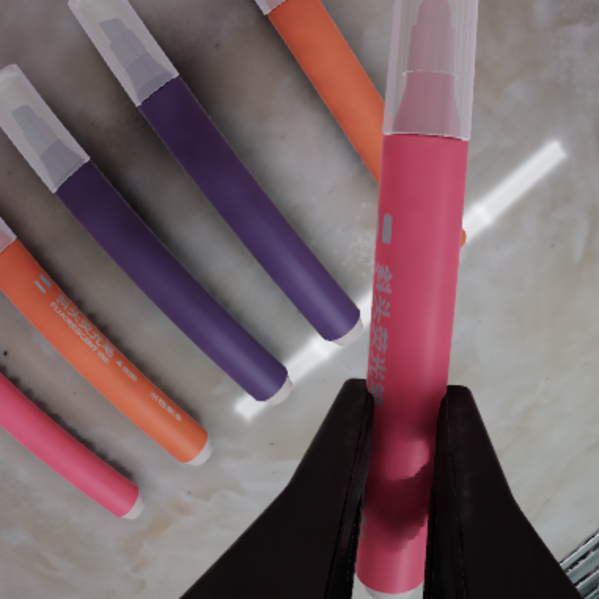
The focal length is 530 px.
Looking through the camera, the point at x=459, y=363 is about 7.9 inches away.
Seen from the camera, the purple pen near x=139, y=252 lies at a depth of 5.9 inches.
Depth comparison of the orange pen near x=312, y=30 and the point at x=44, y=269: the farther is the point at x=44, y=269.
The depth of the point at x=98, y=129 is 5.8 inches.
